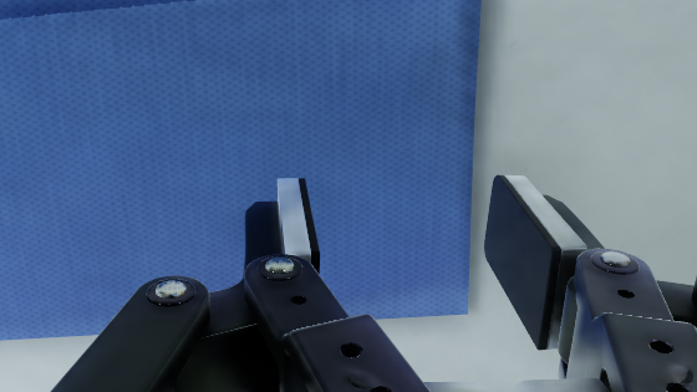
To bring the tool in line with the spot at x=471, y=181, nudge it right.
Along the gripper's pointing direction, the spot at x=471, y=181 lies ahead of the fingertips by 1.9 inches.
